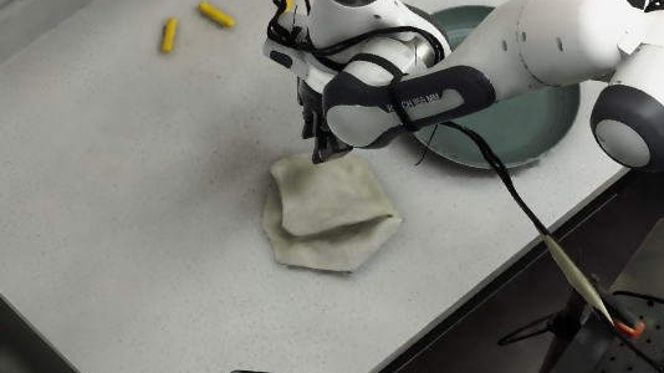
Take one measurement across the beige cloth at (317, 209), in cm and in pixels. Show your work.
True size ≈ 17.9 cm
Edge pixels: (265, 202), (403, 222)
Size in pixels = √((403 − 265)² + (222 − 202)²) = 139 px
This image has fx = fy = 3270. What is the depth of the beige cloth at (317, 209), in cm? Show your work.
Depth = focal length × true size ÷ size in pixels = 3270 × 17.9 ÷ 139 = 421.1 cm
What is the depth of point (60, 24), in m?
4.173
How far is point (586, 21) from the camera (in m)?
3.554
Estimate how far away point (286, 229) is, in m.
4.033
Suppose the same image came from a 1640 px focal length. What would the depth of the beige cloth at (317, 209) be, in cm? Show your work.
Depth = focal length × true size ÷ size in pixels = 1640 × 17.9 ÷ 139 = 211.2 cm
